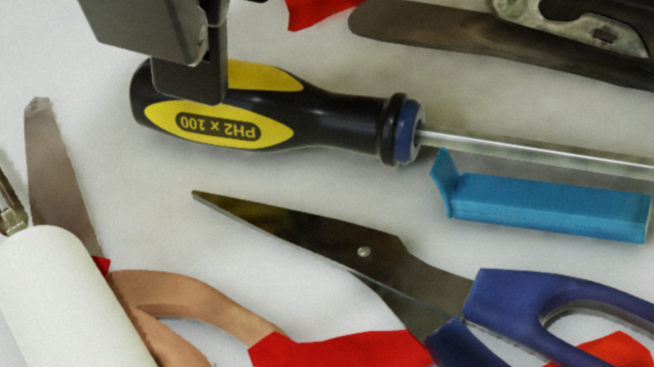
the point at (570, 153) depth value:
14.0 inches
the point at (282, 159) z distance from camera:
15.2 inches
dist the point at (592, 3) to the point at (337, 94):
3.6 inches
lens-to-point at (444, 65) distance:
16.3 inches
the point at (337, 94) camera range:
14.7 inches
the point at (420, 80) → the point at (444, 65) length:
0.4 inches
